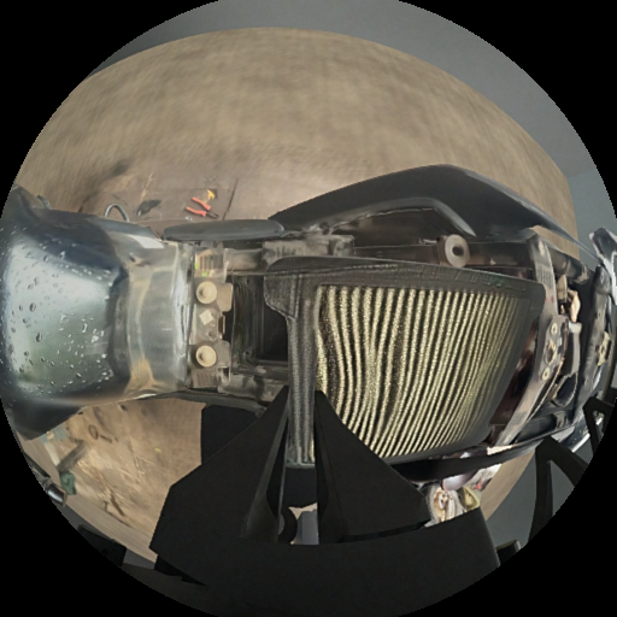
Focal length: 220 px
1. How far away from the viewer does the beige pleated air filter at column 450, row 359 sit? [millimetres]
Depth: 90 millimetres.
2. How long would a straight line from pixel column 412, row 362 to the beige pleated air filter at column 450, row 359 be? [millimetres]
I get 21 millimetres.
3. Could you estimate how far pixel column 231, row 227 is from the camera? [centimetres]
Pixel column 231, row 227 sits about 28.7 centimetres away.
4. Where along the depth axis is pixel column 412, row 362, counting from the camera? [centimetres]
Its depth is about 9.0 centimetres.
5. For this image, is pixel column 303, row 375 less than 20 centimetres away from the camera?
Yep.
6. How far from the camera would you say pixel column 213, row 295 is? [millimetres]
It's roughly 234 millimetres from the lens.
